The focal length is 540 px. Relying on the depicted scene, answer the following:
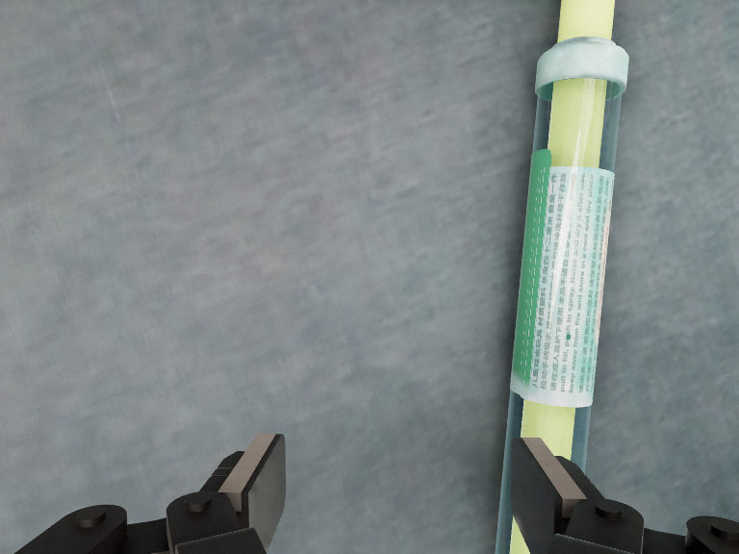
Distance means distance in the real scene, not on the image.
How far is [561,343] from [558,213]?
4.4 cm

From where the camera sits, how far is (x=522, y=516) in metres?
0.14

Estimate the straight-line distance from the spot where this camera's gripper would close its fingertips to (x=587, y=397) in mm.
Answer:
77

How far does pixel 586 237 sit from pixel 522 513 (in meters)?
0.09

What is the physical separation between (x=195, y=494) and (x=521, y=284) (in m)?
0.13

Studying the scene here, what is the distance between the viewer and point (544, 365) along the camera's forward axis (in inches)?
7.24

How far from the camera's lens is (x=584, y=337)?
0.18 m

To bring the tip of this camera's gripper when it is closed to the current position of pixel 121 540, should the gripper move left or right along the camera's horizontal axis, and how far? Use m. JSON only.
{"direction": "left", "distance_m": 0.053}

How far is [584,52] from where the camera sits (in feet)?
0.59

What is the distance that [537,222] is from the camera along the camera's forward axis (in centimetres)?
18.8

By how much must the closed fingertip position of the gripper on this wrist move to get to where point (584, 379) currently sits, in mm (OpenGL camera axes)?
(65, 18, -36)

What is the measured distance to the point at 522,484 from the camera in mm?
137

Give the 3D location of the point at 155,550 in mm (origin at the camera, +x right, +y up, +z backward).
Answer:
(-39, -50, -99)

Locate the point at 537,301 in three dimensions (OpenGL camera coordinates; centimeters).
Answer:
(5.8, -0.8, -18.6)

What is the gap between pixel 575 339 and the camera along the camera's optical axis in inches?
7.16

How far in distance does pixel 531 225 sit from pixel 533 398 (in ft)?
0.20

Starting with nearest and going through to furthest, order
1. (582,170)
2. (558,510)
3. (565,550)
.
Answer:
(565,550), (558,510), (582,170)

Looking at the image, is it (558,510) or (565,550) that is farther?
(558,510)

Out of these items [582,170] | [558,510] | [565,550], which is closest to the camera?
[565,550]

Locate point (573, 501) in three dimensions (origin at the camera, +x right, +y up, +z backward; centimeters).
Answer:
(4.1, -4.6, -11.0)

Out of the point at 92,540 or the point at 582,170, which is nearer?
the point at 92,540

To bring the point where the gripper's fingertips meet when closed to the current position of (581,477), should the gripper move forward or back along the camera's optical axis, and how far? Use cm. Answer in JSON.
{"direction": "back", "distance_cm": 1.9}

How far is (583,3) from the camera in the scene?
18.5cm

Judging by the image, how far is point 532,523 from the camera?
127 mm

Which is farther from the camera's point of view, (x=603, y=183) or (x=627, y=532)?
(x=603, y=183)

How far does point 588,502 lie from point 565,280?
0.09m
